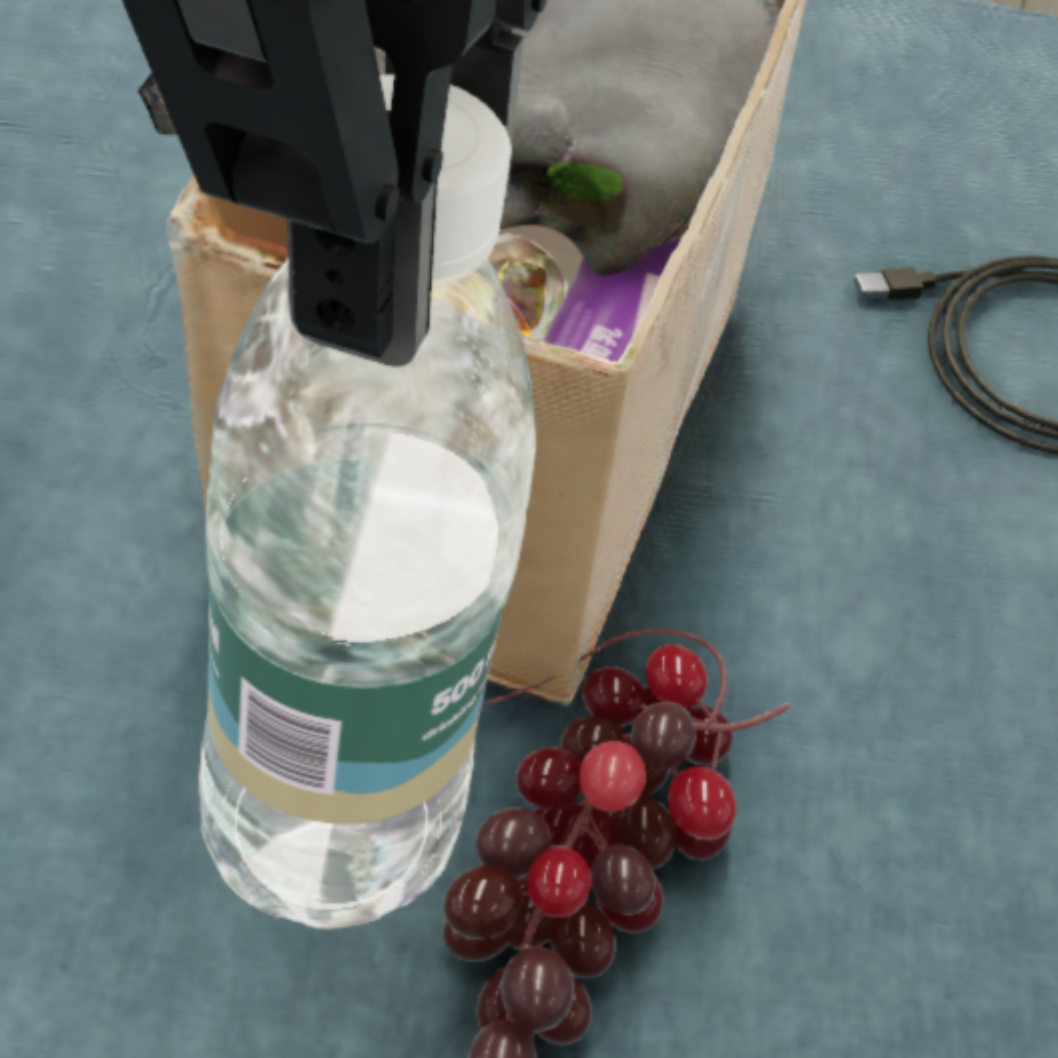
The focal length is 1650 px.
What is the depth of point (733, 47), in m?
0.562
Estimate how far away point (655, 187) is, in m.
0.516
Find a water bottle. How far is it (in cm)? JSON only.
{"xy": [354, 723], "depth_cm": 34.1}
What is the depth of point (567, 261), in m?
0.574
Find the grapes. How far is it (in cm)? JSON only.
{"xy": [627, 830], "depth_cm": 49.8}
